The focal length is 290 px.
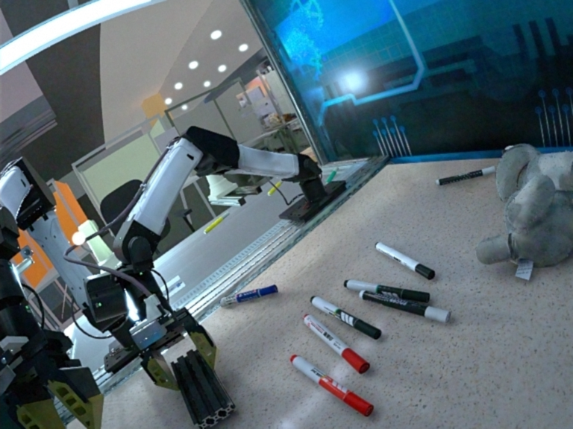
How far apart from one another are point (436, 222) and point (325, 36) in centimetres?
69.4

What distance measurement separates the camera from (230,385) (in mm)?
372

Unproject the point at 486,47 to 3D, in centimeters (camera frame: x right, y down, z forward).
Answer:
(47.2, -39.5, 49.4)

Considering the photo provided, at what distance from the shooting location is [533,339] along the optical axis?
214 mm

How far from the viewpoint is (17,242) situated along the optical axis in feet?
0.772

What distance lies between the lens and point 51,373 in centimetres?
16.4

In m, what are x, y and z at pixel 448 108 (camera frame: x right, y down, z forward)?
(0.439, -0.289, 0.674)

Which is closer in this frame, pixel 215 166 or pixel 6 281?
pixel 6 281

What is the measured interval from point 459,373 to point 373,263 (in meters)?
0.263

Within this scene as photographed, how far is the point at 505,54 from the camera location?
46.9 centimetres

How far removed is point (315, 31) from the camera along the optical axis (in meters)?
0.836

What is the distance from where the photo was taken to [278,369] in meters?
0.368

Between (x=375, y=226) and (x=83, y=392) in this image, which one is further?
(x=375, y=226)

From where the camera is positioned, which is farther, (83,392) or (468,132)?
(468,132)

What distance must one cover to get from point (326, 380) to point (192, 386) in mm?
196

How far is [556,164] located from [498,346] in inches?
9.11

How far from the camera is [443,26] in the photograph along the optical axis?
0.542m

